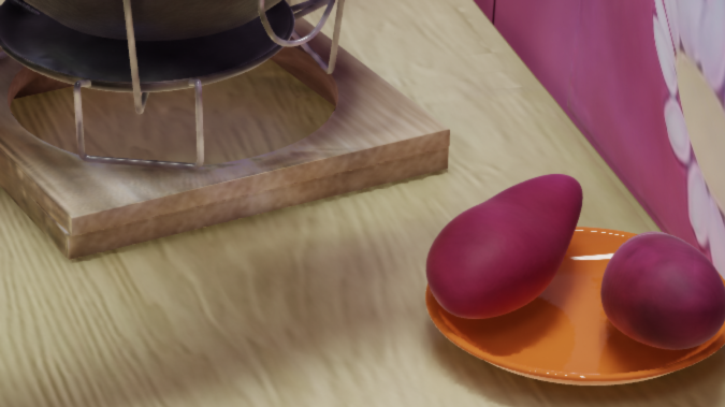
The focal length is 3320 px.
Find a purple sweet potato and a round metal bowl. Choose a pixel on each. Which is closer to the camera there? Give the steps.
Purple sweet potato: at (672, 275), depth ≈ 154.1 cm
Round metal bowl: at (170, 44), depth ≈ 177.0 cm
Depths: 154.1 < 177.0
Closer to the camera: purple sweet potato
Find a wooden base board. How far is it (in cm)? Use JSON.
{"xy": [92, 214], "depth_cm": 167.6}
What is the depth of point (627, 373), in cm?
155.3
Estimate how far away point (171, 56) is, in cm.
175.7
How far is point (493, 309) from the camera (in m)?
1.583
